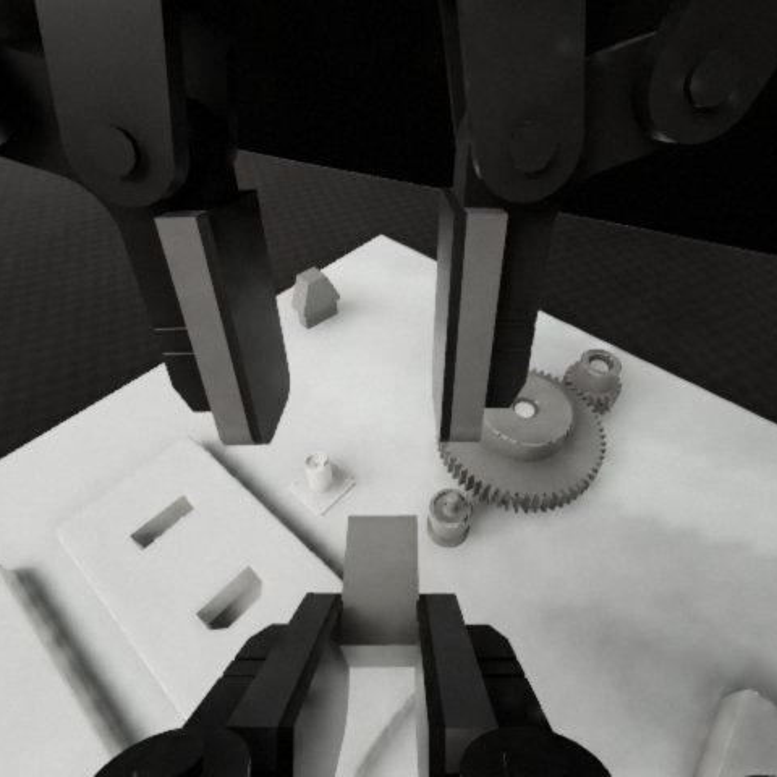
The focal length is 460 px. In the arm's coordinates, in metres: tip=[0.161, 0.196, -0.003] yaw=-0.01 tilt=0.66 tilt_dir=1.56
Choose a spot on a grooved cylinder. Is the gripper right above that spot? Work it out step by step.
Grooved cylinder: at (450, 531)
Going straight down, the gripper lands at: (388, 719)
Gap right in the image ≈ 0.018 m
Gap up in the image ≈ 0.047 m
Image right, in the arm's axes = (cos(yaw), sin(yaw)) = (cos(-0.01), sin(-0.01)) = (1.000, -0.010)
Image up, in the arm's axes = (-sin(yaw), cos(yaw)) = (0.010, 1.000)
Move = gap right × image right + gap up × image up = 0.018 × (1.000, -0.010) + 0.047 × (0.010, 1.000) = (0.018, 0.047) m
New position = tip + move = (0.161, 0.196) + (0.018, 0.047) = (0.179, 0.243) m
Length of the move = √(0.018² + 0.047²) = 0.050 m
Lined up (within 0.02 m)? 0.050 ≥ 0.02, so no
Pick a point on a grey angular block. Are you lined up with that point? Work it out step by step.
Grey angular block: at (309, 298)
Going straight down, the gripper lands at: (388, 719)
Gap right in the image ≈ -0.041 m
Gap up in the image ≈ 0.157 m
Image right, in the arm's axes = (cos(yaw), sin(yaw)) = (cos(-0.01), sin(-0.01)) = (1.000, -0.010)
Image up, in the arm's axes = (-sin(yaw), cos(yaw)) = (0.010, 1.000)
Move = gap right × image right + gap up × image up = -0.041 × (1.000, -0.010) + 0.157 × (0.010, 1.000) = (-0.039, 0.157) m
New position = tip + move = (0.161, 0.196) + (-0.039, 0.157) = (0.122, 0.353) m
Length of the move = √((-0.039)² + 0.157²) = 0.162 m
Lined up (within 0.02 m)? 0.162 ≥ 0.02, so no
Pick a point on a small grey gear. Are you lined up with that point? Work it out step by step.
Small grey gear: at (607, 394)
Going straight down, the gripper lands at: (388, 719)
Gap right in the image ≈ 0.084 m
Gap up in the image ≈ 0.106 m
Image right, in the arm's axes = (cos(yaw), sin(yaw)) = (cos(-0.01), sin(-0.01)) = (1.000, -0.010)
Image up, in the arm's axes = (-sin(yaw), cos(yaw)) = (0.010, 1.000)
Move = gap right × image right + gap up × image up = 0.084 × (1.000, -0.010) + 0.106 × (0.010, 1.000) = (0.085, 0.105) m
New position = tip + move = (0.161, 0.196) + (0.085, 0.105) = (0.246, 0.301) m
Length of the move = √(0.085² + 0.105²) = 0.135 m
Lined up (within 0.02 m)? 0.135 ≥ 0.02, so no
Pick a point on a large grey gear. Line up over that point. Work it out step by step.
Large grey gear: at (546, 460)
Going straight down, the gripper lands at: (388, 719)
Gap right in the image ≈ 0.053 m
Gap up in the image ≈ 0.076 m
Image right, in the arm's axes = (cos(yaw), sin(yaw)) = (cos(-0.01), sin(-0.01)) = (1.000, -0.010)
Image up, in the arm's axes = (-sin(yaw), cos(yaw)) = (0.010, 1.000)
Move = gap right × image right + gap up × image up = 0.053 × (1.000, -0.010) + 0.076 × (0.010, 1.000) = (0.054, 0.075) m
New position = tip + move = (0.161, 0.196) + (0.054, 0.075) = (0.215, 0.271) m
Length of the move = √(0.054² + 0.075²) = 0.092 m
Lined up already (within 0.02 m)? 0.092 ≥ 0.02, so no
